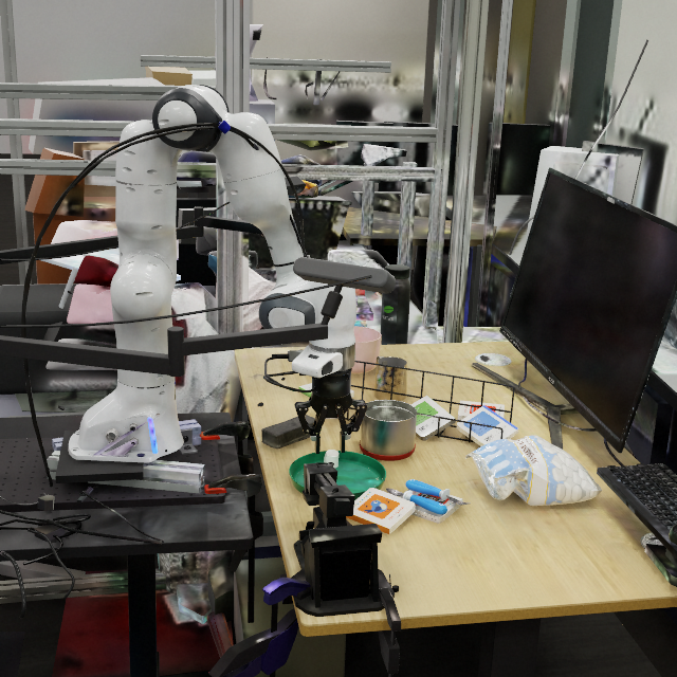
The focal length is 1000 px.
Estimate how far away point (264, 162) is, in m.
1.75
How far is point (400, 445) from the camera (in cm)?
197.8
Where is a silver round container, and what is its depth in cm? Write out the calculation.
Pixel: (392, 440)
Edges: (360, 429), (415, 431)
Size in the image = sqrt((415 - 360)^2 + (431 - 429)^2) = 55 px
Real size ≈ 11.0 cm
Depth = focal length * real size / size in the image = 1000 * 11.0 / 55 = 200.0 cm
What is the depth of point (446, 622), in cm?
150.4
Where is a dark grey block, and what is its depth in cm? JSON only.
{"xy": [292, 434], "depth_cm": 204.2}
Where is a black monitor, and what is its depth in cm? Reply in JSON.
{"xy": [617, 308], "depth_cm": 200.3}
